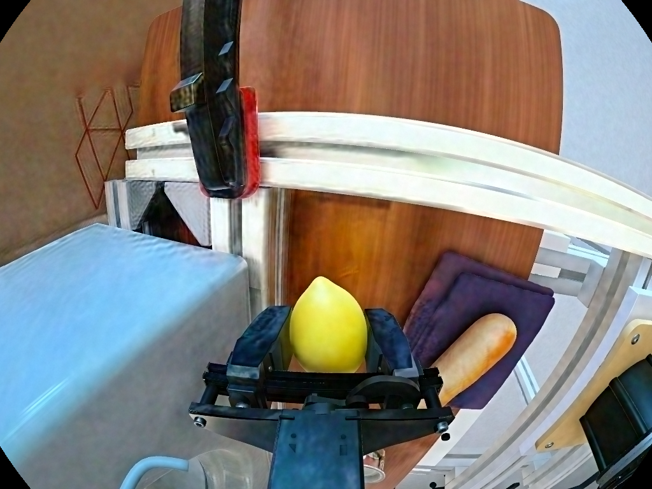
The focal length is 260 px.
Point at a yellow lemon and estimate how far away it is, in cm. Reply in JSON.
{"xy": [326, 326], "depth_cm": 11.3}
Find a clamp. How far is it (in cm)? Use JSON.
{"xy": [208, 27], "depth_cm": 8.7}
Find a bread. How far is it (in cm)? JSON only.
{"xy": [475, 360], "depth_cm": 13.5}
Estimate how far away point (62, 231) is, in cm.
15.4
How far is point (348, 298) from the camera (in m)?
0.12
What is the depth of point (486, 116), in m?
0.12
